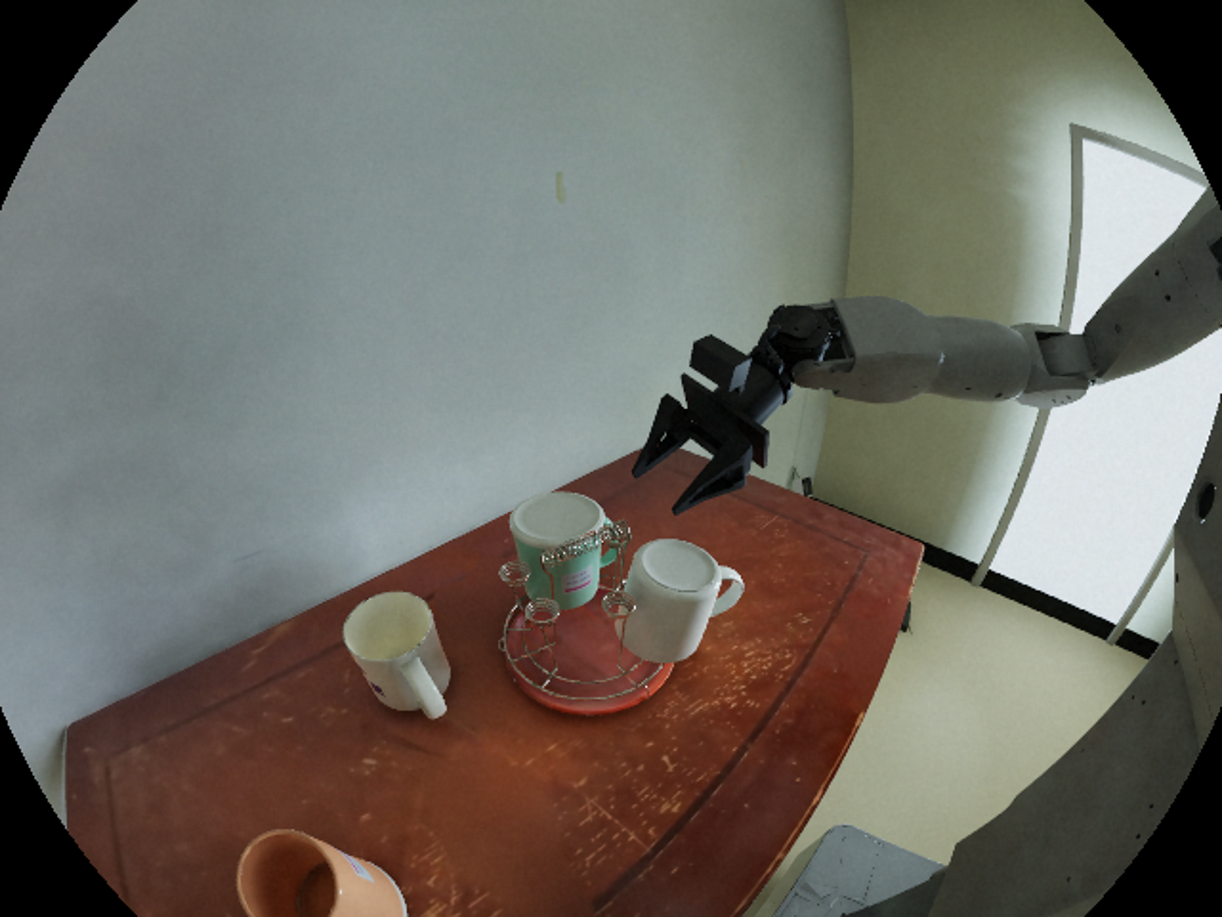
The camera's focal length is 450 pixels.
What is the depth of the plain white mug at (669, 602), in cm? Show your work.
Physical size: about 12.3 cm
Edge pixels: (634, 655), (704, 550)
Apparent size = sqrt((704 - 634)^2 + (655 - 550)^2) = 126 px
Depth = focal length * physical size / apparent size = 450 * 12.3 / 126 = 43.9 cm
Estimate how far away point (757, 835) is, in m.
0.269
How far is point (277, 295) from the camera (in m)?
0.361
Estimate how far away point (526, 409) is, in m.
0.667
